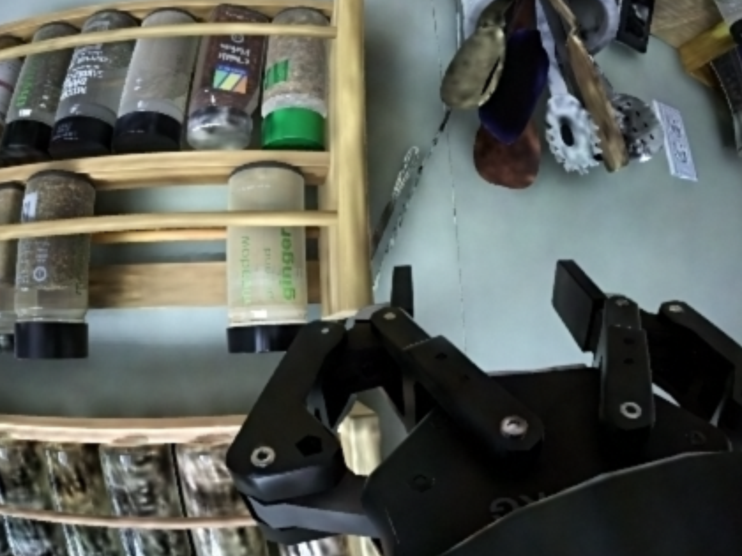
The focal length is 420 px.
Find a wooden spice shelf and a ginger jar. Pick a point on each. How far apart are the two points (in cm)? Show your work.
Wooden spice shelf: pixel (345, 138), depth ≈ 21.2 cm
Ginger jar: pixel (267, 258), depth ≈ 21.0 cm
Difference in the image plane ≈ 7.6 cm
Depth difference = 21.2 - 21.0 = 0.2 cm
Total distance = sqrt(difference in the image plane^2 + depth difference^2) = sqrt(7.6^2 + 0.2^2) = 7.6 cm
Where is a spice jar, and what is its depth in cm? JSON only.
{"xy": [52, 278], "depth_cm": 16.7}
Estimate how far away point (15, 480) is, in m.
0.153
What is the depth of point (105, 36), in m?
0.177
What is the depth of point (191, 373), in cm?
26.0
